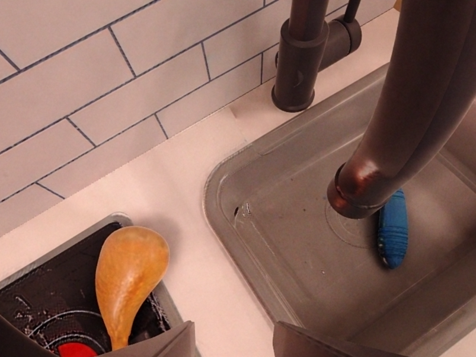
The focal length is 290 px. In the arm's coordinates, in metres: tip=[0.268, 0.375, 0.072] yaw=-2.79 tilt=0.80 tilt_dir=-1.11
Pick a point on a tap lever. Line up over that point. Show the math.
Tap lever: pixel (353, 6)
Spot straight below the gripper: (242, 319)
Error right in the picture ~ 0.086 m
Error up in the picture ~ 0.199 m
Picture right, in the arm's axes = (cos(yaw), sin(yaw)) = (cos(-2.79), sin(-2.79)) = (-0.939, -0.344)
Picture up, in the arm's axes = (-sin(yaw), cos(yaw)) = (0.344, -0.939)
Move = error right * picture right + error up * picture up = 0.086 * (-0.939, -0.344) + 0.199 * (0.344, -0.939) = (-0.012, -0.216) m
Target = tip + move = (0.268, 0.375) + (-0.012, -0.216) = (0.256, 0.159) m
Length of the move = sqrt((-0.012)**2 + (-0.216)**2) = 0.216 m
Lined up to begin with (within 0.02 m)? 0.216 >= 0.02, so no
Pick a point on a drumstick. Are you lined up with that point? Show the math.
Drumstick: pixel (132, 263)
Spot straight below the gripper: (242, 319)
Error right in the picture ~ -0.064 m
Error up in the picture ~ 0.033 m
Picture right, in the arm's axes = (cos(yaw), sin(yaw)) = (cos(-2.79), sin(-2.79)) = (-0.939, -0.344)
Picture up, in the arm's axes = (-sin(yaw), cos(yaw)) = (0.344, -0.939)
Move = error right * picture right + error up * picture up = -0.064 * (-0.939, -0.344) + 0.033 * (0.344, -0.939) = (0.071, -0.009) m
Target = tip + move = (0.268, 0.375) + (0.071, -0.009) = (0.339, 0.366) m
Length of the move = sqrt(0.071**2 + (-0.009)**2) = 0.072 m
Lined up (within 0.02 m)? 0.072 >= 0.02, so no
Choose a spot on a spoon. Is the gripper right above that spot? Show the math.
Spoon: pixel (396, 244)
Spot straight below the gripper: (242, 319)
Error right in the picture ~ 0.129 m
Error up in the picture ~ 0.056 m
Picture right, in the arm's axes = (cos(yaw), sin(yaw)) = (cos(-2.79), sin(-2.79)) = (-0.939, -0.344)
Picture up, in the arm's axes = (-sin(yaw), cos(yaw)) = (0.344, -0.939)
Move = error right * picture right + error up * picture up = 0.129 * (-0.939, -0.344) + 0.056 * (0.344, -0.939) = (-0.102, -0.097) m
Target = tip + move = (0.268, 0.375) + (-0.102, -0.097) = (0.166, 0.278) m
Length of the move = sqrt((-0.102)**2 + (-0.097)**2) = 0.141 m
Lined up (within 0.02 m)? 0.141 >= 0.02, so no
